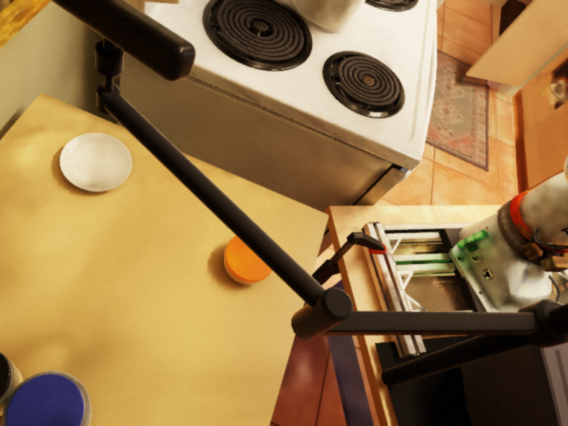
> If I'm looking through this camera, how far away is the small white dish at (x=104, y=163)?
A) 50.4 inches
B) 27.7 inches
B
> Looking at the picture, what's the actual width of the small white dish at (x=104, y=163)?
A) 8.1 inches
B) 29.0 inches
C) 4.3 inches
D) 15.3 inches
C
